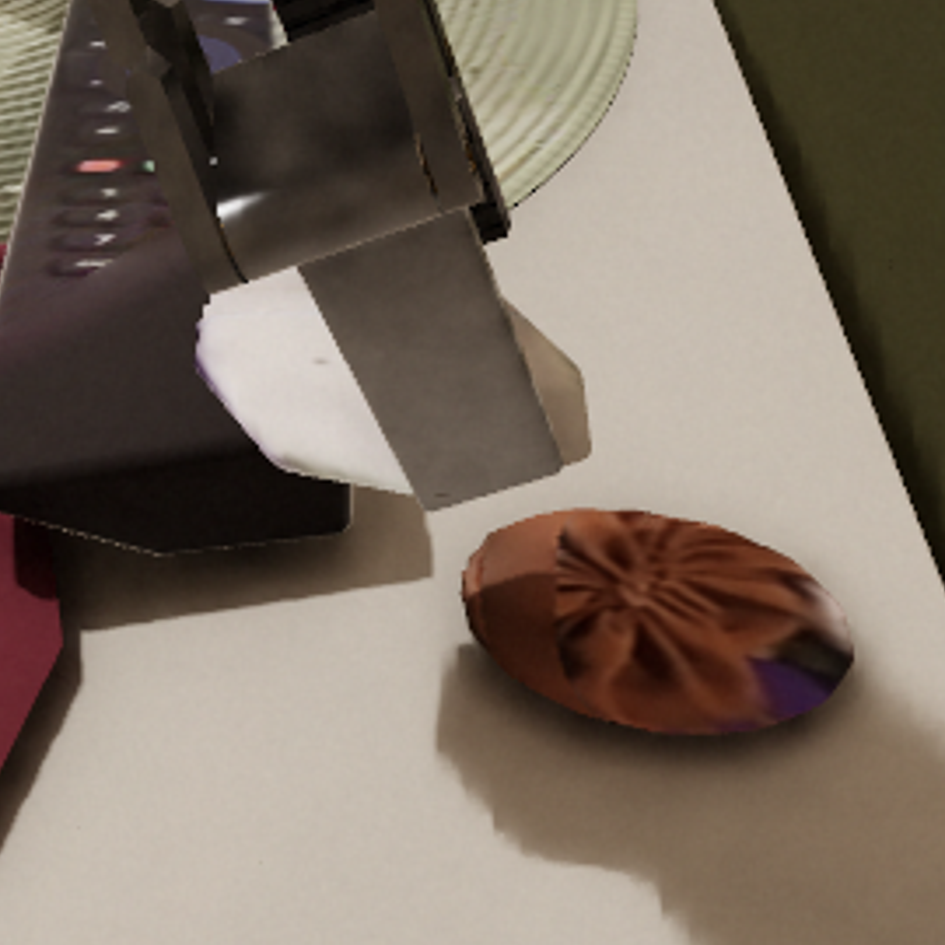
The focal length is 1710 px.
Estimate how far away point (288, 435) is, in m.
0.252
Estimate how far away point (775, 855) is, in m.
0.293
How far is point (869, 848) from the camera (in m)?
0.293
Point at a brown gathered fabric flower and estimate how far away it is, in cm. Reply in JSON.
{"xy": [575, 600], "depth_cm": 31.8}
